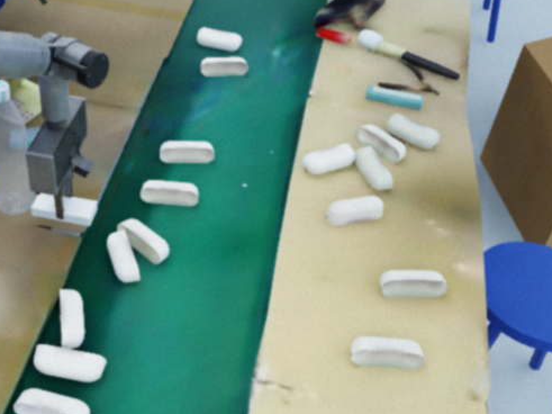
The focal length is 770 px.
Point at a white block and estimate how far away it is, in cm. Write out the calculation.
Location: (42, 206)
Opposite edges: (33, 203), (95, 214)
Size in pixels = √((95 - 33)² + (214 - 203)²) = 63 px
Physical size ≈ 10.8 cm
Depth = focal length · physical size / size in pixels = 770 · 10.8 / 63 = 132.0 cm
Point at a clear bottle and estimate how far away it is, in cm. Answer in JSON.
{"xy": [7, 181], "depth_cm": 133.9}
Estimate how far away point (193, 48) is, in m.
1.884
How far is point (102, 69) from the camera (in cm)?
109.5
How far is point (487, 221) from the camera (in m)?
2.548
